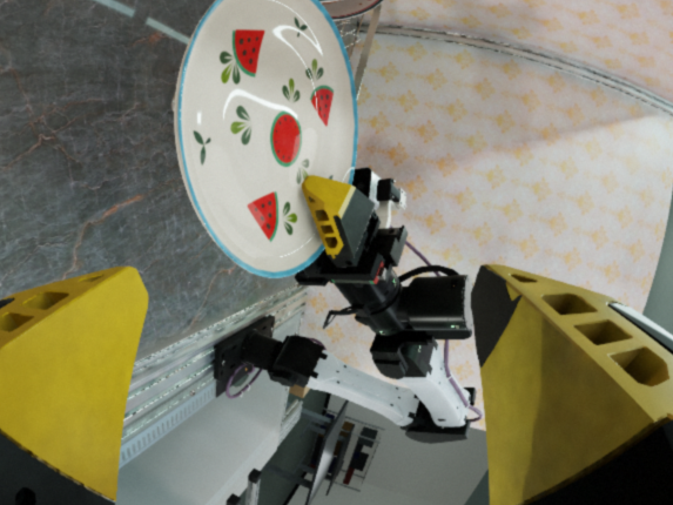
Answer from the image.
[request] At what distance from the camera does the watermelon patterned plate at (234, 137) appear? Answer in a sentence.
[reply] I'd say 7.1 inches.
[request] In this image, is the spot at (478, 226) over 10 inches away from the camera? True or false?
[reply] true
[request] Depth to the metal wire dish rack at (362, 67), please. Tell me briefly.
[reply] Roughly 21.0 inches.
